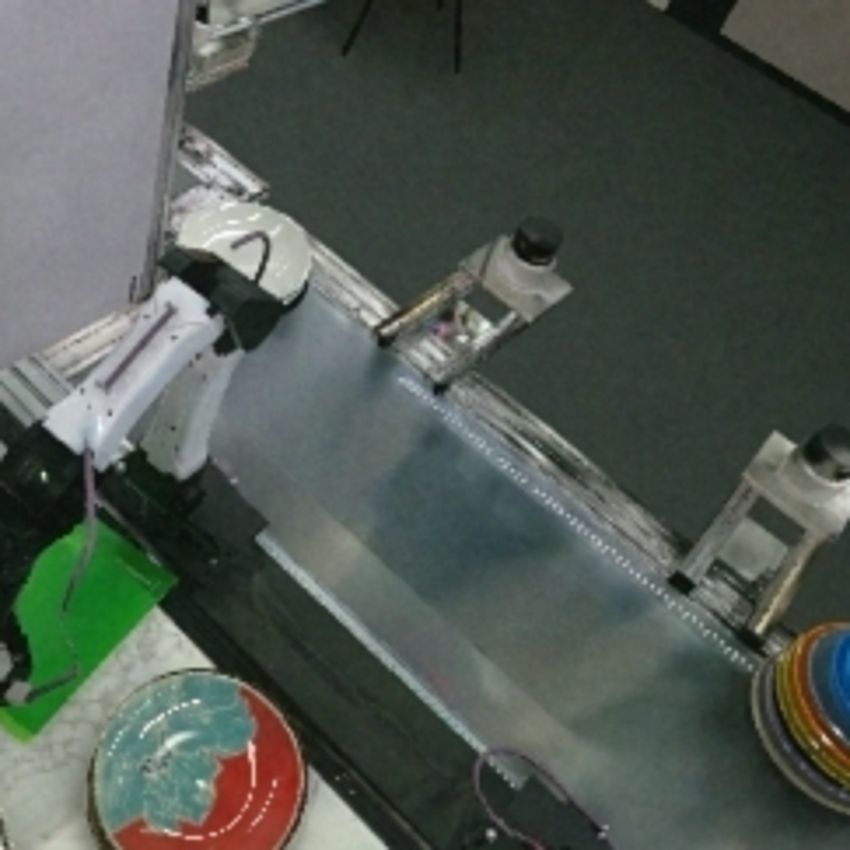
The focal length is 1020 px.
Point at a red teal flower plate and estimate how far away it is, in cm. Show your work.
Location: (197, 795)
Opposite edges: (94, 780), (303, 780)
Size in the image = 303 - 94 = 209 px
True size ≈ 21.6 cm
Depth = focal length * true size / size in the image = 1020 * 21.6 / 209 = 105.4 cm
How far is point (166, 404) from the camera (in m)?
1.08
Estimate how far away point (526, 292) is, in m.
1.64
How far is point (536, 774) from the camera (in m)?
1.17
